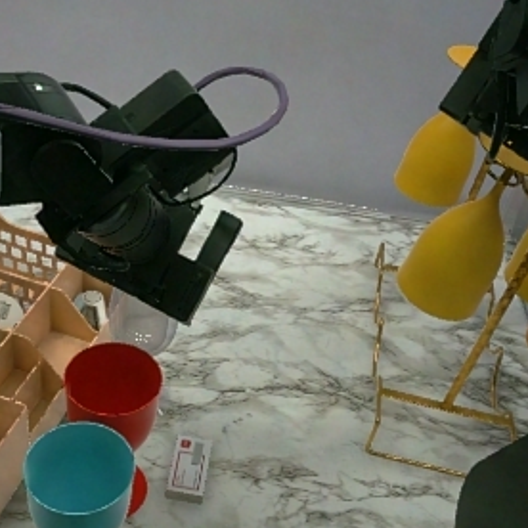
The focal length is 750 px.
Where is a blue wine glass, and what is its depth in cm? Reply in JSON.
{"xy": [92, 469], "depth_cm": 63.7}
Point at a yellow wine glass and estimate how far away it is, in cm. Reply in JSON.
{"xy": [431, 155], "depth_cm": 86.2}
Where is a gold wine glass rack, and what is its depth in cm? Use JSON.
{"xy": [479, 343], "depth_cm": 75.9}
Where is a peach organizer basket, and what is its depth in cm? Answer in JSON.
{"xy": [16, 385], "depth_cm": 79.1}
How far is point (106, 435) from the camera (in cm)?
60.8
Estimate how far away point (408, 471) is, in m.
0.81
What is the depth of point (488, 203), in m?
0.66
